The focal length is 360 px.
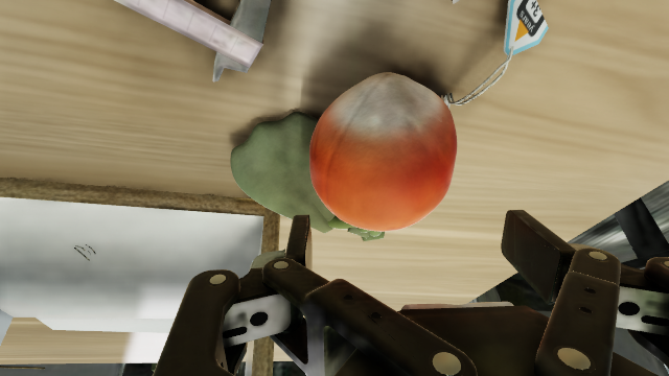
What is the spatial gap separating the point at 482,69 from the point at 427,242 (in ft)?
0.69

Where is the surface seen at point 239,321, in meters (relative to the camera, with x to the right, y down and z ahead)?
(-0.028, 0.039, 0.105)

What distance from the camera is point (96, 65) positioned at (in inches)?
7.07

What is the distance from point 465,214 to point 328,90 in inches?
7.36

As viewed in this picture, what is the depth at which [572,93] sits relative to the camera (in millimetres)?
209

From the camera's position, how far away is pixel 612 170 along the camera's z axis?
275mm

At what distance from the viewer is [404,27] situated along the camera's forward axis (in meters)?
0.17

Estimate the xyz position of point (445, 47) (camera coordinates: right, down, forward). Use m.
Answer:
(0.056, -0.070, 0.180)

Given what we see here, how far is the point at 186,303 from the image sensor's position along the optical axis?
9.5 centimetres

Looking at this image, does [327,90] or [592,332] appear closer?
[592,332]

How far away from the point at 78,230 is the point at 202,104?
0.17m

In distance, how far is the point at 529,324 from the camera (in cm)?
8.9

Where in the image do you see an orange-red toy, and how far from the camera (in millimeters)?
(378, 174), 152 millimeters

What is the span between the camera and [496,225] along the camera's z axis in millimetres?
339

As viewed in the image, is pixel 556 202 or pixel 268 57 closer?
pixel 268 57

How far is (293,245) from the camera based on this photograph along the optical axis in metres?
0.13

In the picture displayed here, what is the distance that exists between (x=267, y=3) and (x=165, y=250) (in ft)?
0.80

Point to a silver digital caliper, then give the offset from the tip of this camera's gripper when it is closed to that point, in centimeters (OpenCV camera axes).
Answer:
[238,54], offset (-7.7, -7.7, -0.1)
